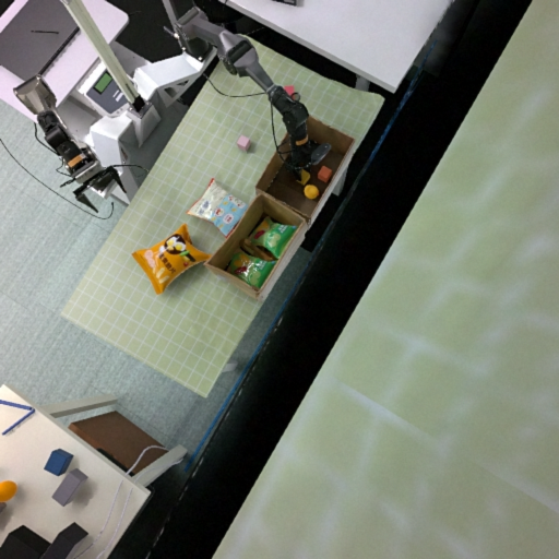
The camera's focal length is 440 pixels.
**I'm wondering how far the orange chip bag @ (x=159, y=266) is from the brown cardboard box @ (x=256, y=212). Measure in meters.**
0.36

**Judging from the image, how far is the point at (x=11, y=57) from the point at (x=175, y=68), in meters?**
0.58

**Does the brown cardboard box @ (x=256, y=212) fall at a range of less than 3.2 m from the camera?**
yes

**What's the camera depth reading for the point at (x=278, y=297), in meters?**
2.21

